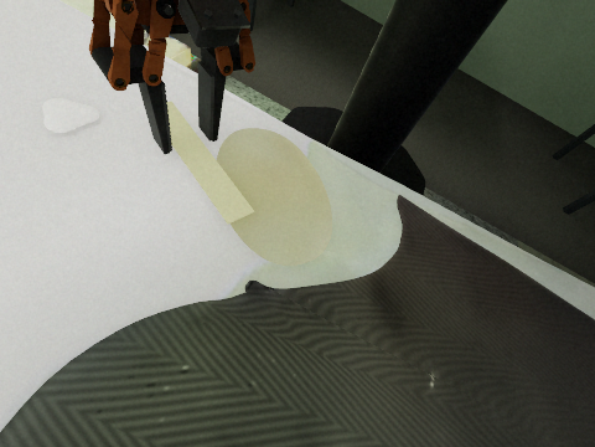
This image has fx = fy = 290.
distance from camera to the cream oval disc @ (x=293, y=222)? 10.0 inches
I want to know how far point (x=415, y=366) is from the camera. 8.5 inches
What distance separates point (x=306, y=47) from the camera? 76.0 inches
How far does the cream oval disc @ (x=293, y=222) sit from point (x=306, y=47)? 80.1 inches
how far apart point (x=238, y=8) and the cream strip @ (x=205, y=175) 5.2 inches
